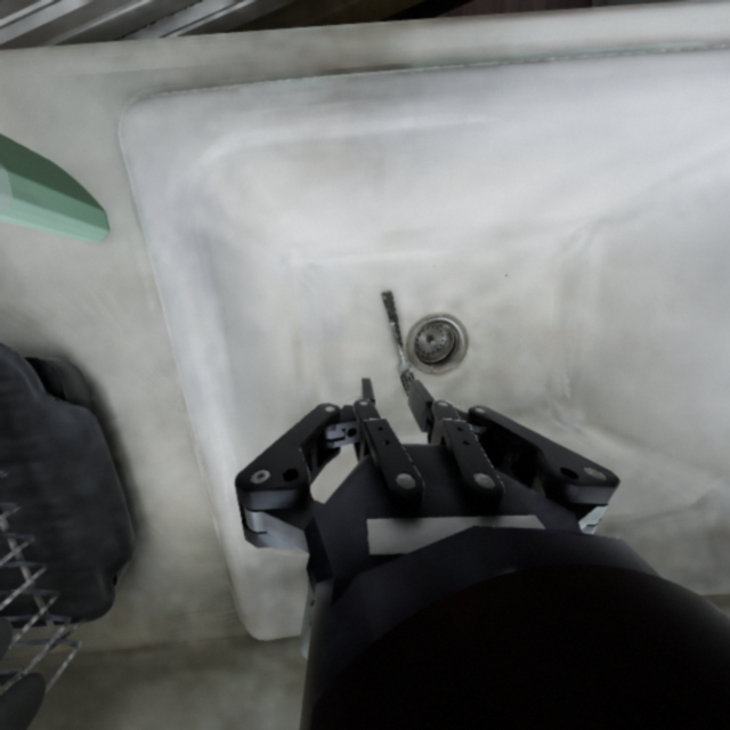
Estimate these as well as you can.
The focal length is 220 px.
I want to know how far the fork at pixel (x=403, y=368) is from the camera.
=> The fork at pixel (x=403, y=368) sits about 407 millimeters away.
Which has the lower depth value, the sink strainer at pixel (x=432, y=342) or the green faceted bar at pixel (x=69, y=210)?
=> The green faceted bar, by the look of it.
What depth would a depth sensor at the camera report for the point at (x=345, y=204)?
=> Somewhere near 248 millimeters.
